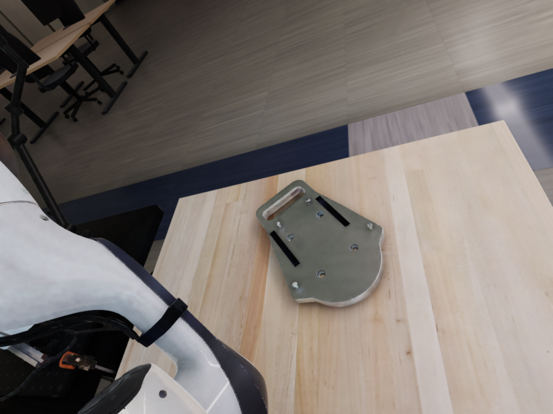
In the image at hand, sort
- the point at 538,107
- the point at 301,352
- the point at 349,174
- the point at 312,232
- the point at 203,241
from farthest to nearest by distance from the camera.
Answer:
the point at 538,107 → the point at 203,241 → the point at 349,174 → the point at 312,232 → the point at 301,352

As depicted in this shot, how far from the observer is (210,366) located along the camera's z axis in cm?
32.3

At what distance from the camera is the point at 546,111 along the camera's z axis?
146.7 centimetres

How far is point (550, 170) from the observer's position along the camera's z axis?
4.265 feet

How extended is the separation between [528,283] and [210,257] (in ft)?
1.787

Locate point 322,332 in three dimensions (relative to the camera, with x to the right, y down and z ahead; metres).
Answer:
(0.071, 0.193, 0.518)

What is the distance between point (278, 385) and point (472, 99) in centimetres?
173.5

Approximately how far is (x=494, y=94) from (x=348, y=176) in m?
1.412

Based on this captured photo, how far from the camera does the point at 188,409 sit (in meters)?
0.227

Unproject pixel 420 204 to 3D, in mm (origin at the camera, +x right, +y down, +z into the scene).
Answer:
(250, -5, 586)

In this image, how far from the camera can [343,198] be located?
0.666 m

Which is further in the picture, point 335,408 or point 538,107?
point 538,107

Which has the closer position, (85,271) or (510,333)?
(85,271)

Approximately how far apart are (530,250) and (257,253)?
0.440 m

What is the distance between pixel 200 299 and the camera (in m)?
0.659

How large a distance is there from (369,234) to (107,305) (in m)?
0.400

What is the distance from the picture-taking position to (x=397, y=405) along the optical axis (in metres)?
0.422

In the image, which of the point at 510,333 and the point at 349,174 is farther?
the point at 349,174

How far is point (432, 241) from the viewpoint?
53.5cm

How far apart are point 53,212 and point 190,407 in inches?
32.32

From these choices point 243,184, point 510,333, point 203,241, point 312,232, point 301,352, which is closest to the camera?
point 510,333

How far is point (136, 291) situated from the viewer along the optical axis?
31.8 centimetres

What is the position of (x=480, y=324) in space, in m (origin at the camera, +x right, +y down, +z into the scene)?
(0.265, 0.152, 0.439)
